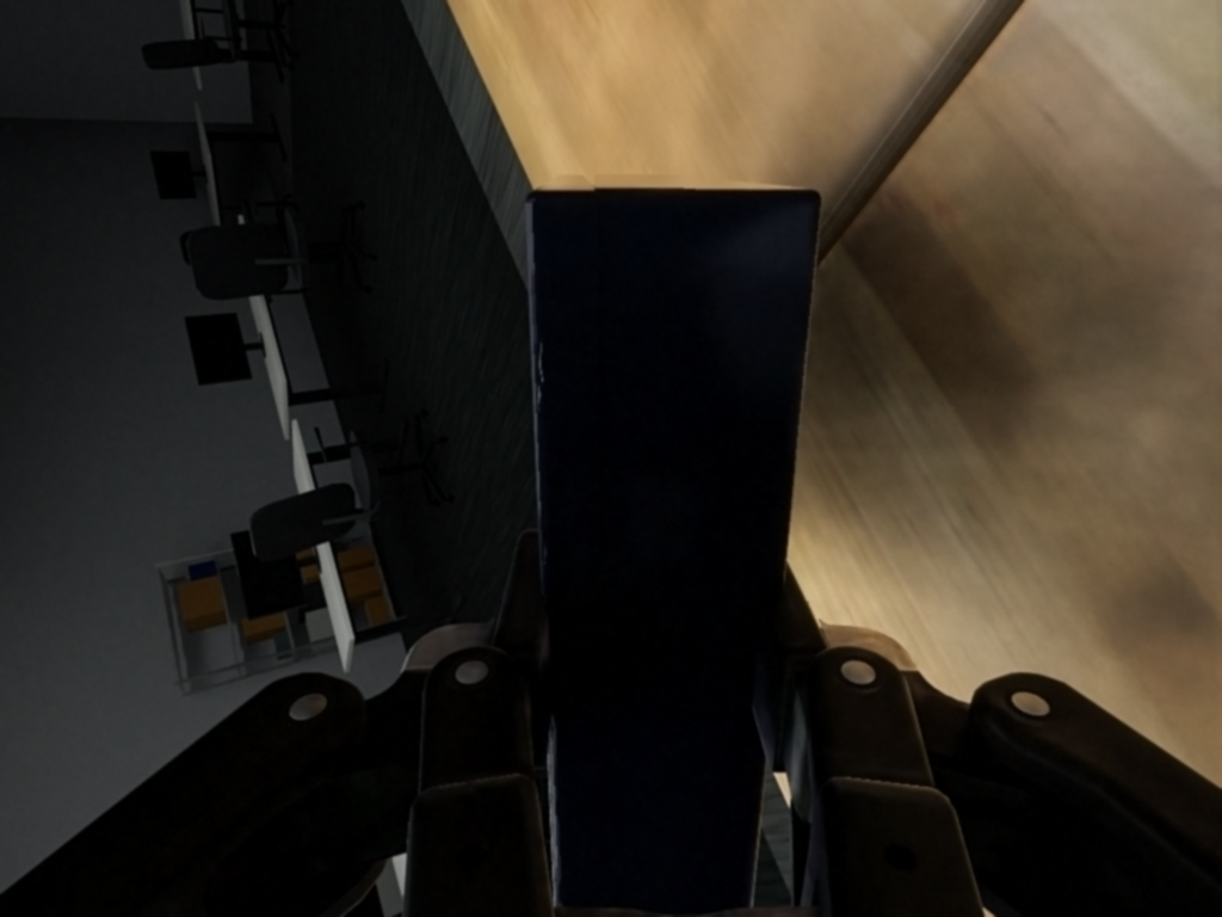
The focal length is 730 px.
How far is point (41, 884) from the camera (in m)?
0.064
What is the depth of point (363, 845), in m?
0.088
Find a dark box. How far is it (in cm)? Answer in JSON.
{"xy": [689, 742], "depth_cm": 12.2}
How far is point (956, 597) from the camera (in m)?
0.222
